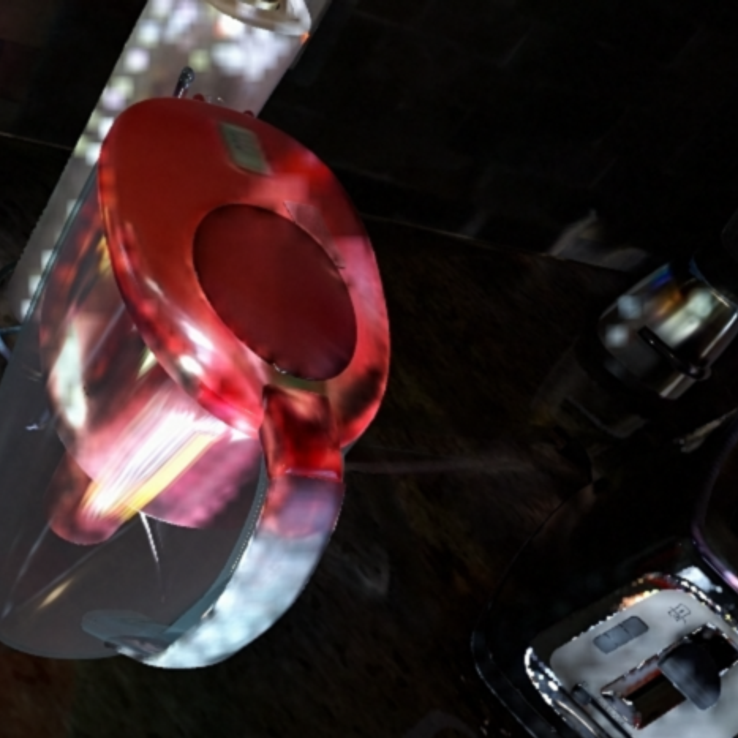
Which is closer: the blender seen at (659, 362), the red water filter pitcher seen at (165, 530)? The red water filter pitcher, by the look of it.
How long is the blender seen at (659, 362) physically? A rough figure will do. 16 cm end to end.
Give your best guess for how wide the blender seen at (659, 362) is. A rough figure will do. My estimate is 11 cm.
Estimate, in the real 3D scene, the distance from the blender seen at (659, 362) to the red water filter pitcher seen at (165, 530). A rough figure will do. 73 cm
